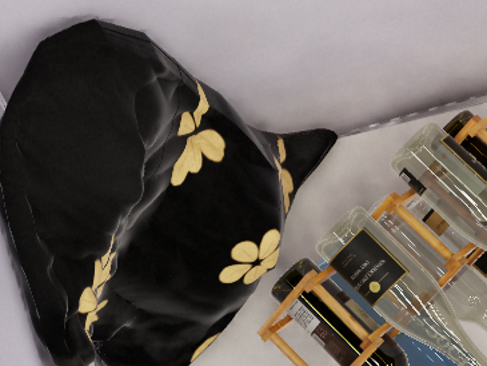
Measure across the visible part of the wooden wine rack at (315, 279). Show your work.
Real span ≈ 13.2 cm
Edge pixels: (289, 292), (361, 365)
Span in pixels = √((361 - 289)² + (365 - 292)²) = 103 px
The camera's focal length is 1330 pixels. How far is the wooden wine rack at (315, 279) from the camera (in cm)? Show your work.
Depth = focal length × real span / span in pixels = 1330 × 13.2 / 103 = 170.4 cm
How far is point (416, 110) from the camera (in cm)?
207.2
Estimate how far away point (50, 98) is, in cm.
140.2
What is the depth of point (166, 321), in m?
1.874
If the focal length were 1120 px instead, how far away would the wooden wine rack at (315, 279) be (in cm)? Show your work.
Depth = focal length × real span / span in pixels = 1120 × 13.2 / 103 = 143.5 cm
